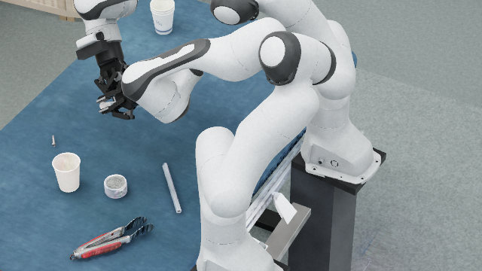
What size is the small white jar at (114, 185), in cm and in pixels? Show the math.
Real span ≈ 6.2 cm
Edge pixels: (103, 185), (127, 185)
Span in pixels = 127 - 103 = 24 px
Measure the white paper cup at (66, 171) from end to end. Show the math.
Real span ≈ 10.5 cm
Edge pixels: (66, 153), (66, 191)
Span in pixels = 191 - 153 = 38 px
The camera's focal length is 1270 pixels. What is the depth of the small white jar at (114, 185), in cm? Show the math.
Distance from the camera = focal length · real span / span in pixels = 1270 · 6.2 / 24 = 328.1 cm
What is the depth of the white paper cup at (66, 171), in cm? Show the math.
Distance from the camera = focal length · real span / span in pixels = 1270 · 10.5 / 38 = 350.9 cm
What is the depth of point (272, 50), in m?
2.81
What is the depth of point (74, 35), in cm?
513.3
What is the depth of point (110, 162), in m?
3.52
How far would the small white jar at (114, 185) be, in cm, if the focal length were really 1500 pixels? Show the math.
Distance from the camera = focal length · real span / span in pixels = 1500 · 6.2 / 24 = 387.5 cm
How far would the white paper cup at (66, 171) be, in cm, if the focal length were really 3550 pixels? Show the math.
Distance from the camera = focal length · real span / span in pixels = 3550 · 10.5 / 38 = 980.9 cm
